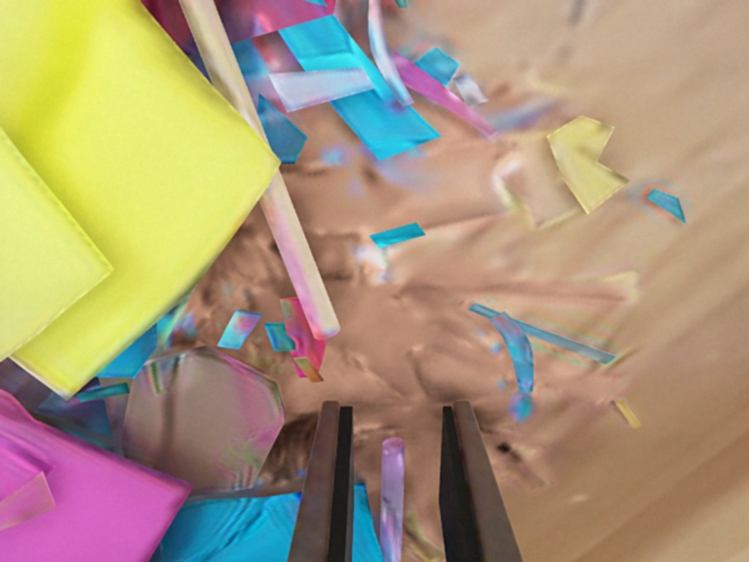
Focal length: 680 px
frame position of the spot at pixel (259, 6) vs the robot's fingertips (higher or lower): Higher
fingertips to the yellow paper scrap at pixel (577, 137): Right 3.8 centimetres, then up 7.4 centimetres, then forward 1.0 centimetres
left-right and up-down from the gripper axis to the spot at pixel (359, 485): Left 0.9 centimetres, then down 1.4 centimetres
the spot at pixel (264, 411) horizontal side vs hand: Left
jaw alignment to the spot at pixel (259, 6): Left 2.7 centimetres, then up 10.0 centimetres
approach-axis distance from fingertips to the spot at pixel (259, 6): 0.7 centimetres
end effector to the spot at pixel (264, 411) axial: 0.6 centimetres
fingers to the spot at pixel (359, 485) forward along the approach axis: 0.5 centimetres
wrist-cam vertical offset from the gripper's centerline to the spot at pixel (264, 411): Up 0.8 centimetres
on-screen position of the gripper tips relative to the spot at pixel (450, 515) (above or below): Above
